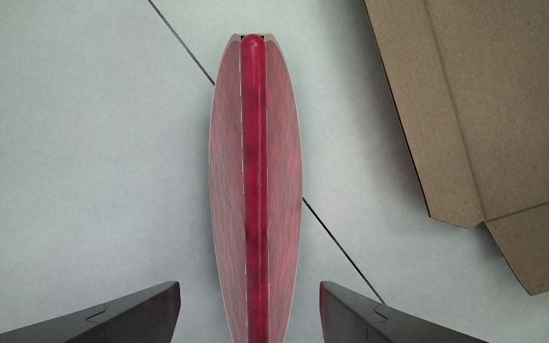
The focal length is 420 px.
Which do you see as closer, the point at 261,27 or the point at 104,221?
the point at 261,27

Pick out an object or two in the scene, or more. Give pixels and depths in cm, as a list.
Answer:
- red watermelon slice (244, 246): 15.5 cm

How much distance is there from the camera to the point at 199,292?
0.729 feet

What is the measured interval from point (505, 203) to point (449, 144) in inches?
1.66

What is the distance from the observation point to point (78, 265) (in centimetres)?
22.2

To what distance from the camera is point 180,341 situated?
0.747 ft

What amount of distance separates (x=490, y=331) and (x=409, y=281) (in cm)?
5.2

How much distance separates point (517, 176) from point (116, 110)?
0.20 meters

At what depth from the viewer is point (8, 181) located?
21.5 cm

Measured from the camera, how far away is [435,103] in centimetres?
18.8

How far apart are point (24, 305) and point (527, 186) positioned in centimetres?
26.8

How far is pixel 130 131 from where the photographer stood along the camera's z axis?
0.21m

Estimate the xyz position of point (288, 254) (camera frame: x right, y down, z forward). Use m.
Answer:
(0.006, 0.037, 0.186)

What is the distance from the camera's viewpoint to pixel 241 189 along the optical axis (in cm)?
15.1

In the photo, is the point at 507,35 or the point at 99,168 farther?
the point at 99,168

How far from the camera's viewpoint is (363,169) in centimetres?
20.7

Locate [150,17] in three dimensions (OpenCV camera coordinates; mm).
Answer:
(-59, -73, 198)

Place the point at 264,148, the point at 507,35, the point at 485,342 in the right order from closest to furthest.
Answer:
the point at 485,342 → the point at 264,148 → the point at 507,35
